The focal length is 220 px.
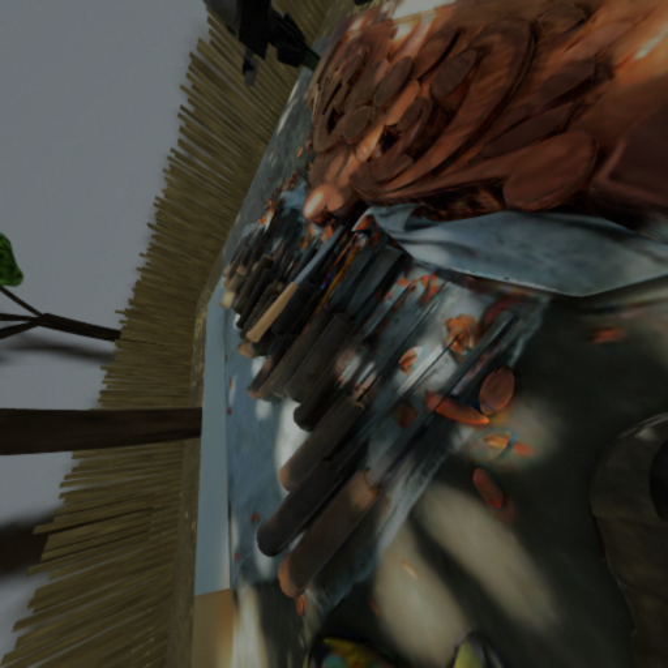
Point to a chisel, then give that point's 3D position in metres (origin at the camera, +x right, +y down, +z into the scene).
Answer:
[303, 377], at (-0.037, 0.053, 0.262)

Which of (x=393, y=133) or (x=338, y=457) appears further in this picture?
(x=393, y=133)

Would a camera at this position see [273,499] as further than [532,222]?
Yes

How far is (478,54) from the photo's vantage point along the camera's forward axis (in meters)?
0.18

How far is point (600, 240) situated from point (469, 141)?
4.93 inches

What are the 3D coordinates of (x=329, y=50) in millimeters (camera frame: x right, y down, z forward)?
(-9, -568, 430)

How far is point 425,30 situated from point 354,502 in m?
0.49

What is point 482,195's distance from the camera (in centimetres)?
16.6

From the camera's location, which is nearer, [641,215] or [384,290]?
[641,215]

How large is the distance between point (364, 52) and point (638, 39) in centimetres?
35.5

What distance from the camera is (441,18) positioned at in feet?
0.75

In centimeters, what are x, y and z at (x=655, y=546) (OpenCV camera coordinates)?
(12.7, 8.4, 8.5)

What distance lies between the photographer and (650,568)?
8.5 cm

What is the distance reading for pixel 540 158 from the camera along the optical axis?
0.424 feet

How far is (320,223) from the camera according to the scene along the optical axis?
34.6cm

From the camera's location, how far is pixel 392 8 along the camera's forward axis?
293 millimetres

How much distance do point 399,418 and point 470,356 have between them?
3.24 inches

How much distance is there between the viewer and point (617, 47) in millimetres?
122
